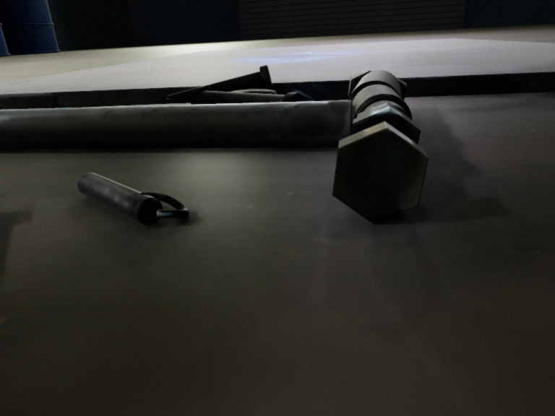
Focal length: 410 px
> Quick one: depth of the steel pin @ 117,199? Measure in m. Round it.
0.16
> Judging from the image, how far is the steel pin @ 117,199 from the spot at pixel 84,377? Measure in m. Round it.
0.09
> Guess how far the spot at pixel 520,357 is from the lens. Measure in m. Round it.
0.09
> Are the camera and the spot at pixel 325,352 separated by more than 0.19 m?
Nope.
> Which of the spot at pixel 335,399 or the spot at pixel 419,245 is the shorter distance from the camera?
spot at pixel 335,399
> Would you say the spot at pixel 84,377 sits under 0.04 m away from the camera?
Nope.
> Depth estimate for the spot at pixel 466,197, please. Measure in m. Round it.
0.17
